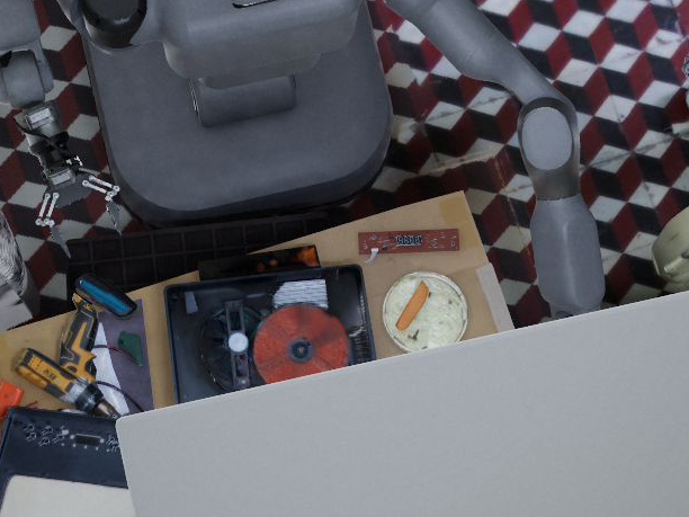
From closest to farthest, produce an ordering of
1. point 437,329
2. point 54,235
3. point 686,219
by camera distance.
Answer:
point 54,235 → point 437,329 → point 686,219

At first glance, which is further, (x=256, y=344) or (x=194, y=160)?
(x=194, y=160)

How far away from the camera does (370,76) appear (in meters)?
3.815

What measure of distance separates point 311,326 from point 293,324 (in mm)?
31

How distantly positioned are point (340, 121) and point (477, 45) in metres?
0.920

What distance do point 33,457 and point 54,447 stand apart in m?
0.039

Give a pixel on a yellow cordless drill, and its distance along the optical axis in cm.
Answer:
(74, 341), 329.1 cm

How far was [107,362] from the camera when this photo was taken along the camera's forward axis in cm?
333.3

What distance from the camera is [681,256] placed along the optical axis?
3765 mm

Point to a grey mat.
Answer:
(131, 375)

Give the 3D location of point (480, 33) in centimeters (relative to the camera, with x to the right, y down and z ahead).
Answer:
(20.5, -34.1, 289.4)

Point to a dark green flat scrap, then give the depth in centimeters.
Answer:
[133,353], 333.3 centimeters

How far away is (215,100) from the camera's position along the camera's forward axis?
12.147 ft

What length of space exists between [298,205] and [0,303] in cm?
63.5

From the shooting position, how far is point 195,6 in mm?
2815

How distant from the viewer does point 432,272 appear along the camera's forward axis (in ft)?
11.117

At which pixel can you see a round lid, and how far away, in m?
[448,305], 3.386 m

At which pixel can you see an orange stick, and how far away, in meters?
(406,312), 3.365 meters

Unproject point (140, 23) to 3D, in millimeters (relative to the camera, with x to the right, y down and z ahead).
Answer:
(-303, -349, 2833)

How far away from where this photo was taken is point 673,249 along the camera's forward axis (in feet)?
12.461

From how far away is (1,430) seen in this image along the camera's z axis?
3232 mm

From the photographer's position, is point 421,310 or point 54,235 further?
point 421,310
